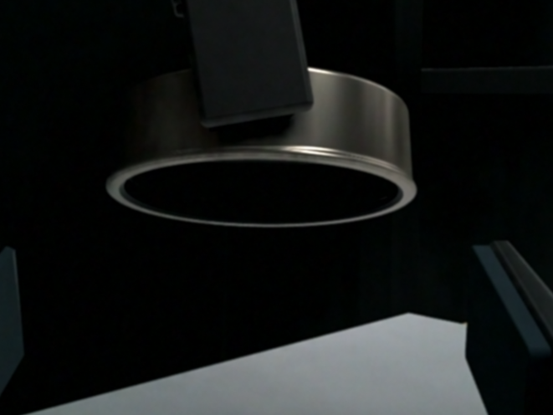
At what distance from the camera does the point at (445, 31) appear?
1.52 m.
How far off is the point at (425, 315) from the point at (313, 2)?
0.54 m.
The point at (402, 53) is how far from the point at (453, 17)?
0.14 m.
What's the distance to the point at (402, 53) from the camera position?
1.44 m.
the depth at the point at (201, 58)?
0.19 m.
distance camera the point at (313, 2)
1.55 m.
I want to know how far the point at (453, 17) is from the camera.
1.52 m.
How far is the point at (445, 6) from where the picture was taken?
1.52 m.
